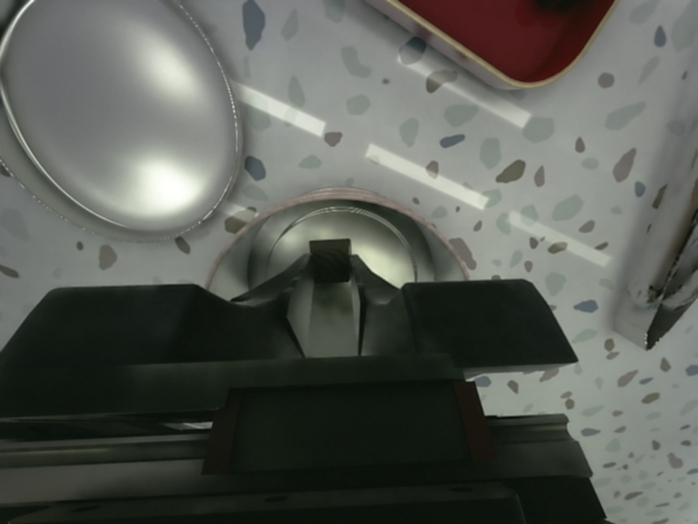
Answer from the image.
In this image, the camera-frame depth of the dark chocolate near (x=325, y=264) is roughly fifteen centimetres.
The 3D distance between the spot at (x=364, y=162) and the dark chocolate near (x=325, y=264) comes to seven centimetres.
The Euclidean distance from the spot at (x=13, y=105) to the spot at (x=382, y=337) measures twenty-four centimetres.
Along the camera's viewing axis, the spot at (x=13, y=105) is fourteen centimetres out.
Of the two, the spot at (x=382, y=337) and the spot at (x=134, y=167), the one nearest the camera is the spot at (x=382, y=337).
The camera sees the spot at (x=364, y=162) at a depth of sixteen centimetres.
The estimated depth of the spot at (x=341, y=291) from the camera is eighteen centimetres.
